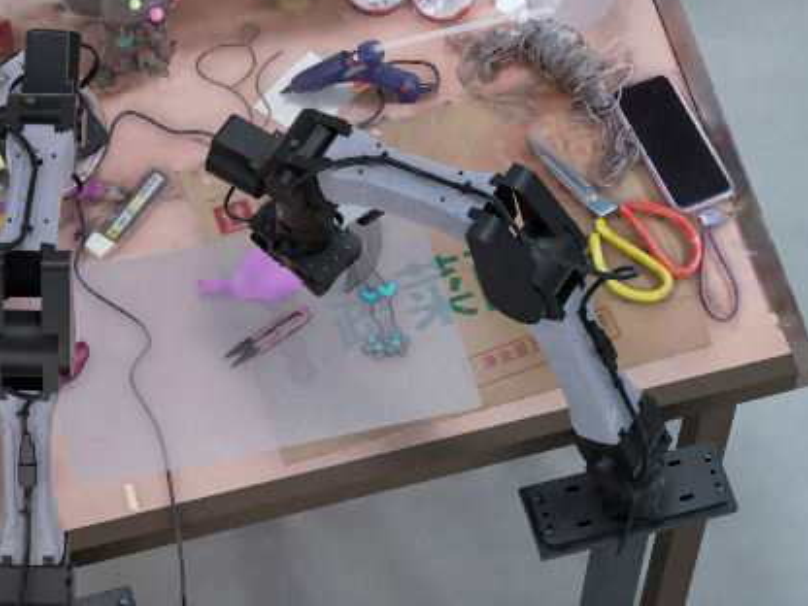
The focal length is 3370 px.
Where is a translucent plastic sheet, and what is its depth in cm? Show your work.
Pixel: (168, 418)
Opposite edges: (77, 377), (450, 302)
Span in the image = sqrt((450 - 77)**2 + (377 - 302)**2) = 380 px
Actual span ~ 39.8 cm
Depth = focal length * actual span / span in the image = 3370 * 39.8 / 380 = 353.0 cm
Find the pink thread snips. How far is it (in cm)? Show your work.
Pixel: (243, 354)
Opposite edges: (237, 357), (308, 310)
Span in the image = sqrt((308 - 237)**2 + (357 - 310)**2) = 85 px
Actual span ~ 9.3 cm
Depth = focal length * actual span / span in the image = 3370 * 9.3 / 85 = 368.7 cm
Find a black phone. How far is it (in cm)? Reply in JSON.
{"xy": [684, 175], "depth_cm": 363.4}
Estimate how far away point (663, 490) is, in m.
3.439
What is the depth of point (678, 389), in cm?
351.7
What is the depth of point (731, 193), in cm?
362.8
